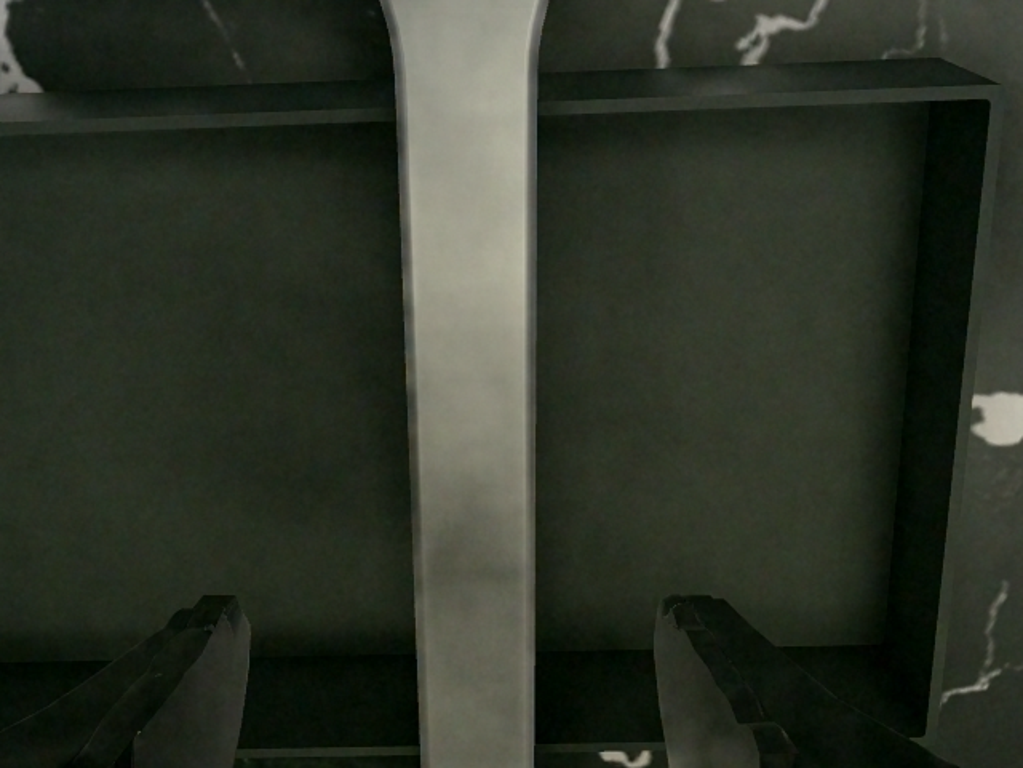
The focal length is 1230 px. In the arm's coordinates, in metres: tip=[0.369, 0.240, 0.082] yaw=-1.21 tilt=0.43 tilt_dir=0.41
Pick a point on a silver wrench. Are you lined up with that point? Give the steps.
Silver wrench: at (480, 490)
Spot straight below the gripper: (473, 489)
Offset right in the image ≈ 0.001 m
Offset up in the image ≈ 0.001 m
Image right, in the arm's axes = (cos(yaw), sin(yaw)) = (cos(-1.21), sin(-1.21)) = (0.353, -0.936)
Image up, in the arm's axes = (-sin(yaw), cos(yaw)) = (0.936, 0.353)
Move = offset right × image right + offset up × image up = 0.001 × (0.353, -0.936) + 0.001 × (0.936, 0.353) = (0.001, -0.001) m
New position = tip + move = (0.369, 0.240) + (0.001, -0.001) = (0.370, 0.239) m
Length of the move = √(0.001² + (-0.001)²) = 0.001 m
Lined up (within 0.02 m)? 0.001 < 0.02, so yes
